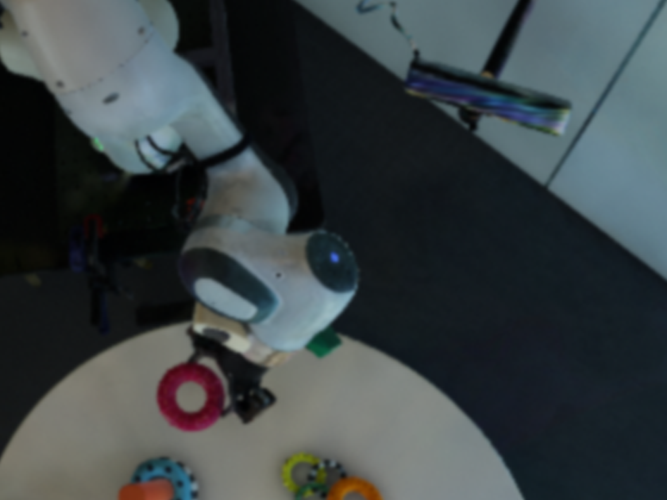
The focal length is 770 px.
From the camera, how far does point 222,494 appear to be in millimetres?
1155

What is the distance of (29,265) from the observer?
50.10 inches

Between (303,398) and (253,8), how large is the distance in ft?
2.358

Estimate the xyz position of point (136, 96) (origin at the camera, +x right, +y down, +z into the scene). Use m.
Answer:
(-0.170, -0.127, 0.639)

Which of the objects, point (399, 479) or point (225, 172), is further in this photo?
point (399, 479)

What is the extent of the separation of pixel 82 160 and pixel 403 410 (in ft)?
2.260

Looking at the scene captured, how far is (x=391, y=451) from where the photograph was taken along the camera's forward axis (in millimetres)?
1164

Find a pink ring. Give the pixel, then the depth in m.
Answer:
(213, 405), 1.010 m

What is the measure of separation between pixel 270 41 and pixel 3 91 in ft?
1.712

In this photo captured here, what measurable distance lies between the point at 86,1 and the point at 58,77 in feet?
0.232

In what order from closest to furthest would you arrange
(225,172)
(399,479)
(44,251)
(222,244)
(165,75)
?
(165,75) → (222,244) → (225,172) → (399,479) → (44,251)

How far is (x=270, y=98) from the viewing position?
134.7 centimetres

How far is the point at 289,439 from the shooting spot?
3.851 ft

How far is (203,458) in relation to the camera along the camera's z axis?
1.170 metres

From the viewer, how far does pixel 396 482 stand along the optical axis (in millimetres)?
1151

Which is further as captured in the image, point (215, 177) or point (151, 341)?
point (151, 341)

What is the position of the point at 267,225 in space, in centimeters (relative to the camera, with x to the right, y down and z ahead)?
(-6.9, -2.6, 81.4)

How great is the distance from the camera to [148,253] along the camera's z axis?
1.276 m
